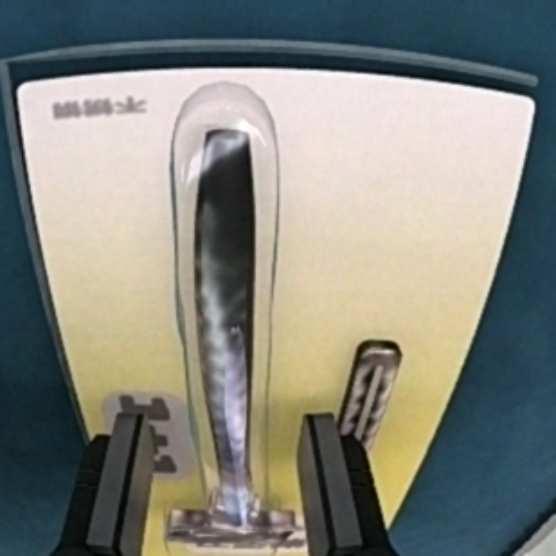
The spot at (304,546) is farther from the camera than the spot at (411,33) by 0.083 m.
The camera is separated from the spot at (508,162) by 0.083 m.
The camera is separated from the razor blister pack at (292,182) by 0.083 m.
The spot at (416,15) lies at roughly 0.072 m from the camera.
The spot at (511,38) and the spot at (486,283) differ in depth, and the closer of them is the spot at (511,38).
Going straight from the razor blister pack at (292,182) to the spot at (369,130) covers 0.017 m.
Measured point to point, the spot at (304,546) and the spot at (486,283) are 0.120 m apart.
